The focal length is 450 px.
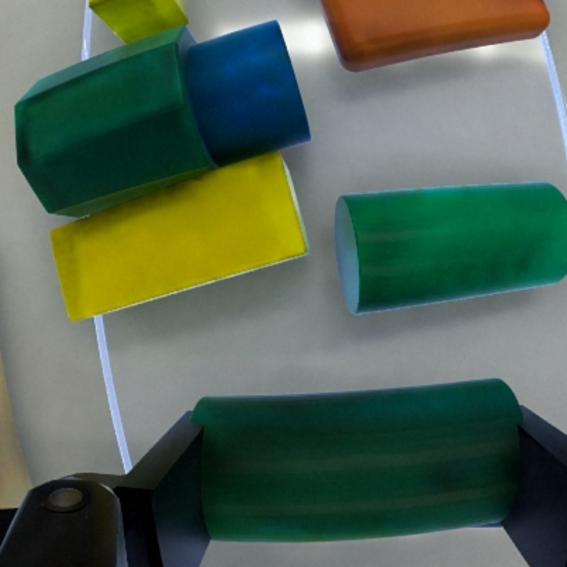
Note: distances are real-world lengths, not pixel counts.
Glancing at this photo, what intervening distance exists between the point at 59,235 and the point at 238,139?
53mm

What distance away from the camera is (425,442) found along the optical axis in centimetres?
6.9

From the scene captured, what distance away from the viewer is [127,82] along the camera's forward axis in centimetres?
8.9

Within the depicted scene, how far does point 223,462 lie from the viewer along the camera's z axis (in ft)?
0.234

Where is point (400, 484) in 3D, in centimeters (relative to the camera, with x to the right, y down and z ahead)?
(1.9, 3.3, 6.7)

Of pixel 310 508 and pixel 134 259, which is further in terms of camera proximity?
pixel 134 259

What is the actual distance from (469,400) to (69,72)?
0.117m

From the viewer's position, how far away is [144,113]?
0.291 ft

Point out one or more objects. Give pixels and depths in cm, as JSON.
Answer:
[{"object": "green cylinder", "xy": [472, 425], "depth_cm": 6.9}, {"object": "dark green block", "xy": [97, 163], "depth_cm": 9.6}, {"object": "yellow bar", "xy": [170, 255], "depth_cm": 10.5}, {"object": "short blue cylinder", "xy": [242, 107], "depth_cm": 9.4}]

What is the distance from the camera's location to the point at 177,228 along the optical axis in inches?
4.12

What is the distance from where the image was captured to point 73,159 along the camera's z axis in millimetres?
94

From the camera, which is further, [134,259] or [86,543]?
[134,259]

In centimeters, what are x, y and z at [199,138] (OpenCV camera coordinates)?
(-1.9, -3.2, 9.5)

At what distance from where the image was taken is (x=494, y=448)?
0.219 ft

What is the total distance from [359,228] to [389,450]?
0.157 feet

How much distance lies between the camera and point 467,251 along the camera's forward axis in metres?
0.097

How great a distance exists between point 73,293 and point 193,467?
0.208 feet

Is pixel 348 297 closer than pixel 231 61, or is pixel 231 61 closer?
pixel 231 61
